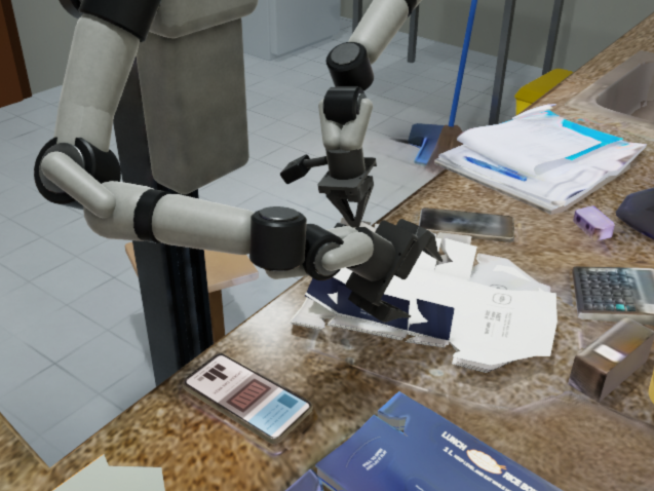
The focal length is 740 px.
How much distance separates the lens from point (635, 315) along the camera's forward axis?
110.6cm

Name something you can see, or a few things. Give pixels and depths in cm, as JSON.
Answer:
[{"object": "calculator", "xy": [606, 287], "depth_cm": 116.4}, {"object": "phone", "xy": [264, 398], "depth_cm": 97.1}]

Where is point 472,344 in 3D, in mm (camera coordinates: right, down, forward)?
(205, 139, 1041)

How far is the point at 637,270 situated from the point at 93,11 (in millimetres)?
901

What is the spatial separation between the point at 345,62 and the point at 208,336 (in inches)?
30.40

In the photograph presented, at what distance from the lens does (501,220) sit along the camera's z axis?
1.34 m

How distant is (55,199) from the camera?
91.3 cm

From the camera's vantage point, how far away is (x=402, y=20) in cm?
117.9

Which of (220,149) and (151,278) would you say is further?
(151,278)

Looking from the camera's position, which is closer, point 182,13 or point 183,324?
point 182,13

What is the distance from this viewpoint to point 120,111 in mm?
1331

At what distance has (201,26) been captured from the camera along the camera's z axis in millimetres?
1114

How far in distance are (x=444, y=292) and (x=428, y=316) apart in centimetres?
12.5

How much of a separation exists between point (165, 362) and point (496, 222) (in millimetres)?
791

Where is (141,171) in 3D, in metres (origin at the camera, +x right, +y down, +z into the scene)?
(-0.343, -0.137, 1.373)

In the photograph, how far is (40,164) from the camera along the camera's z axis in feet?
3.02

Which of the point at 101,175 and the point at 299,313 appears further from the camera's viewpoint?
the point at 299,313

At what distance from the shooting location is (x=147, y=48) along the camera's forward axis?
114.3 centimetres
